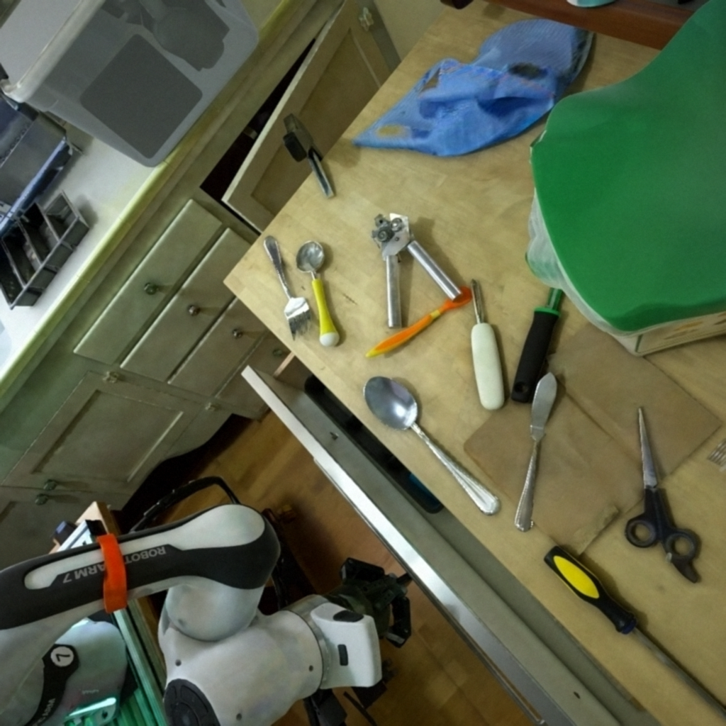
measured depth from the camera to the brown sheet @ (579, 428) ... 0.561 metres.
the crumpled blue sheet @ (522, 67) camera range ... 0.678 metres.
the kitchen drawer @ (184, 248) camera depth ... 1.224 metres.
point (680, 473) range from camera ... 0.511 metres.
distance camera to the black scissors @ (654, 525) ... 0.502 metres.
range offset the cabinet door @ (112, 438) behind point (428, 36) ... 0.616 metres.
